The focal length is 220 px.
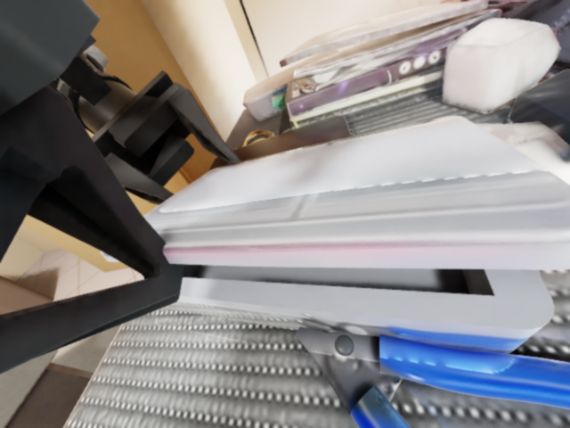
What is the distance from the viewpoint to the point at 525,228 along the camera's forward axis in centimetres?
4.6

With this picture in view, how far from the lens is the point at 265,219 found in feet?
0.279

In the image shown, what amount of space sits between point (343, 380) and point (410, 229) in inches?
2.64

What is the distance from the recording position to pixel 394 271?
10.7 centimetres

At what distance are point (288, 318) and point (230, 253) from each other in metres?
0.046

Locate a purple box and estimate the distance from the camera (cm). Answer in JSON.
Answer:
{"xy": [334, 93], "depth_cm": 23.7}

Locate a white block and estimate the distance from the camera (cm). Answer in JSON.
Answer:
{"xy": [489, 59], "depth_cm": 15.7}

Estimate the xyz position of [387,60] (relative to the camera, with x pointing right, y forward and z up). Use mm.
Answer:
(100, 213, 149)

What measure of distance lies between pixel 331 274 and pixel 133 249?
92mm

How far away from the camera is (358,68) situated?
227mm

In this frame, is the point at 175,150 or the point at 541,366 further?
the point at 175,150

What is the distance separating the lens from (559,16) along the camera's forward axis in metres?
0.166

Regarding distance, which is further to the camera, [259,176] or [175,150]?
[175,150]

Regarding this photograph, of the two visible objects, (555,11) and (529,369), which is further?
(555,11)

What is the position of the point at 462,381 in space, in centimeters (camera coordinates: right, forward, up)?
(5.6, 7.0, -5.3)

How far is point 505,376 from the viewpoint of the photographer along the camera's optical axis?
0.217 ft

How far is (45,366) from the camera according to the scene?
14.07 inches

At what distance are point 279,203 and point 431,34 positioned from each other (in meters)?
0.226

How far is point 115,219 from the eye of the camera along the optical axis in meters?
0.072

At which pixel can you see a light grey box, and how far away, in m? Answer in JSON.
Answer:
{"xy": [370, 251], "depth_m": 0.058}

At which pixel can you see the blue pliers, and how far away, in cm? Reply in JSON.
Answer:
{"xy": [390, 360], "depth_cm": 7.9}
